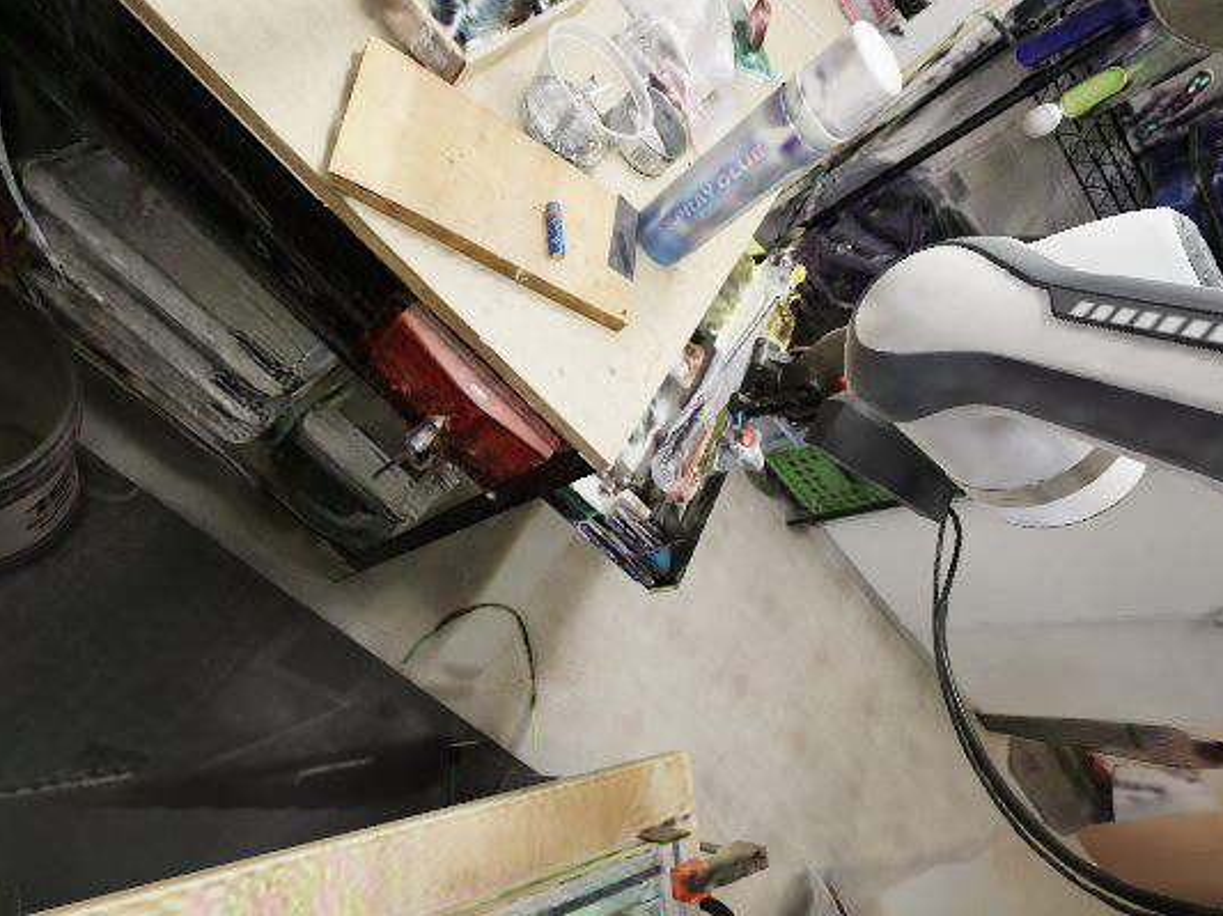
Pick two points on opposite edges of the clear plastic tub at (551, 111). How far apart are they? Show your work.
Real size ≈ 11.1 cm
Edge pixels: (537, 66), (645, 135)
Apparent size = √((645 - 537)² + (135 - 66)²) = 128 px
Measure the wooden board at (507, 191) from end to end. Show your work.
Real size ≈ 26.2 cm
Edge pixels: (346, 108), (636, 257)
Apparent size = √((636 - 346)² + (257 - 108)²) = 326 px
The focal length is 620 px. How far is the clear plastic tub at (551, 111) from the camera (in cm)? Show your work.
Distance from the camera = focal length × real size / apparent size = 620 × 11.1 / 128 = 53.8 cm
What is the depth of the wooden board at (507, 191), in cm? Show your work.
Distance from the camera = focal length × real size / apparent size = 620 × 26.2 / 326 = 49.8 cm
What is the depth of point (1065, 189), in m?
1.56
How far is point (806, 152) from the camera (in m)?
0.51
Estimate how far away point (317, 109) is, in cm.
44.5
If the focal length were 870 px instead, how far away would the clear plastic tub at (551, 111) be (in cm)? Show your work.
Distance from the camera = focal length × real size / apparent size = 870 × 11.1 / 128 = 75.4 cm
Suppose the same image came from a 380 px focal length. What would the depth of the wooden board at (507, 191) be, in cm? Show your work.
Distance from the camera = focal length × real size / apparent size = 380 × 26.2 / 326 = 30.5 cm
